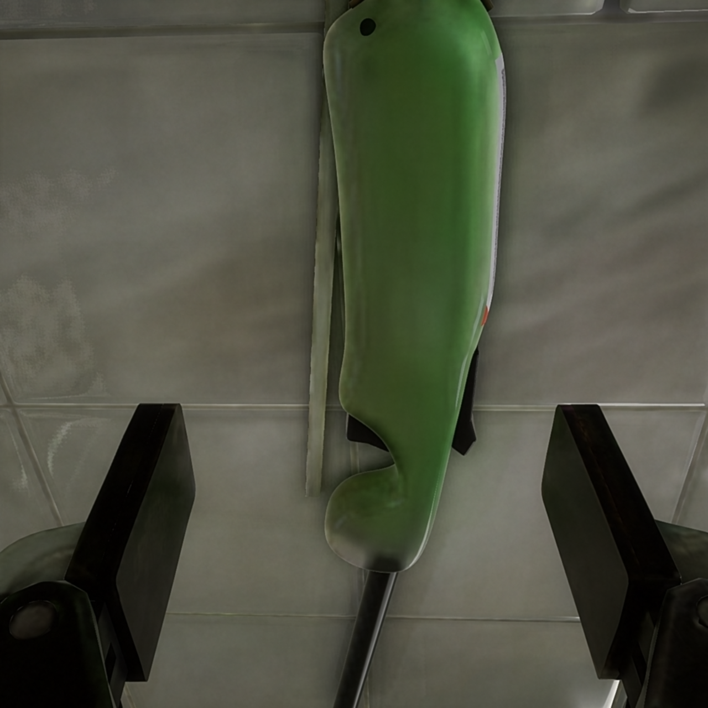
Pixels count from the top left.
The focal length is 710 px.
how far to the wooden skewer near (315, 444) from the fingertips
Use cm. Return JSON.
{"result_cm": 10.5}
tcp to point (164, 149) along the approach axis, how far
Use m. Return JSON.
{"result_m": 0.078}
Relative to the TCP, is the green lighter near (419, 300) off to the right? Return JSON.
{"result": true}
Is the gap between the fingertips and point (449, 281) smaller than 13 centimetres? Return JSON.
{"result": true}
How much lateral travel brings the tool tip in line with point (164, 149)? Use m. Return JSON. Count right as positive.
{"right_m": -0.051}
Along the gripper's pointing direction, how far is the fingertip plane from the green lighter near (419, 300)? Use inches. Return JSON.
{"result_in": 2.2}
